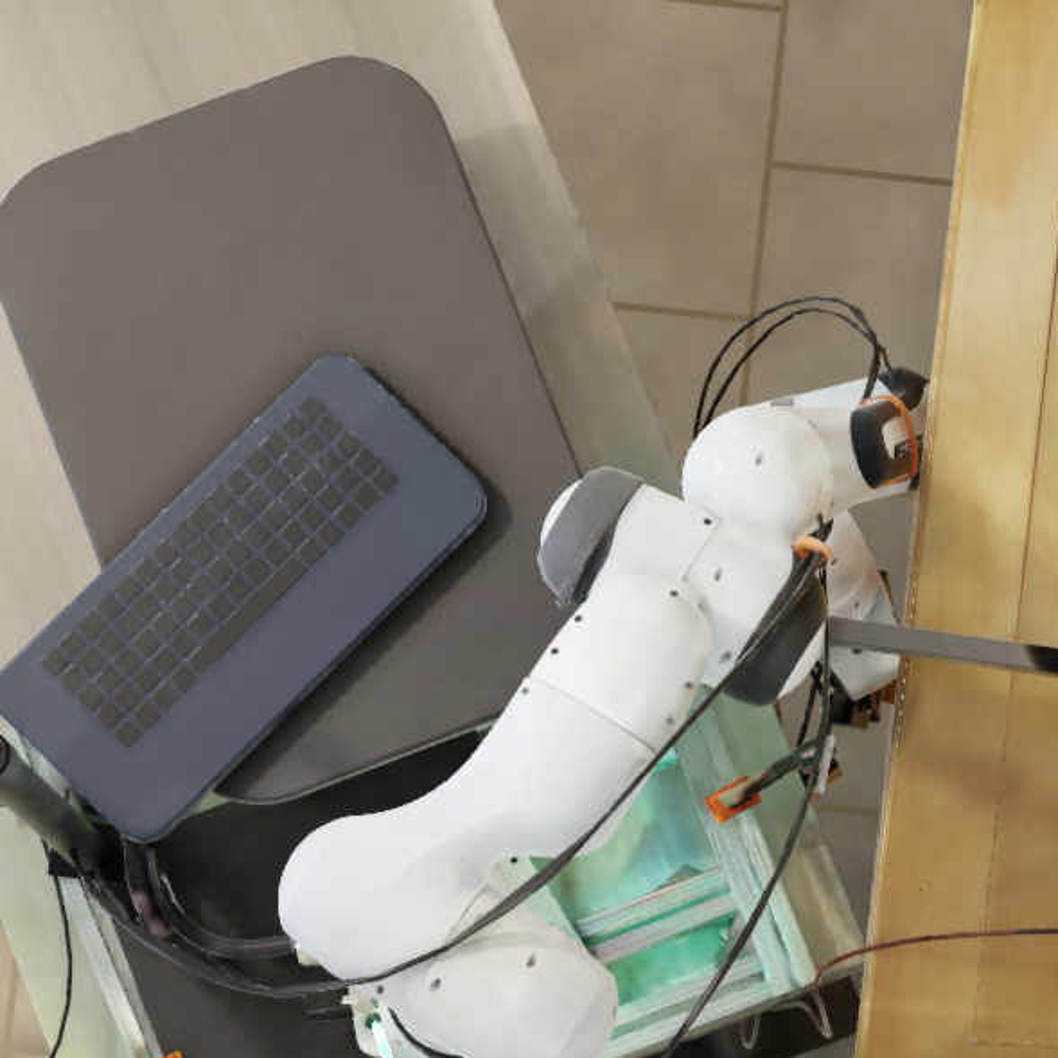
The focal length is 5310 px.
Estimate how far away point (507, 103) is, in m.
4.212
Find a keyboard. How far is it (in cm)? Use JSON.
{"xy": [277, 595], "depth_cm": 392.5}
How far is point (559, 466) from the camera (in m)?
3.979
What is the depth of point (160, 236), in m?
3.985
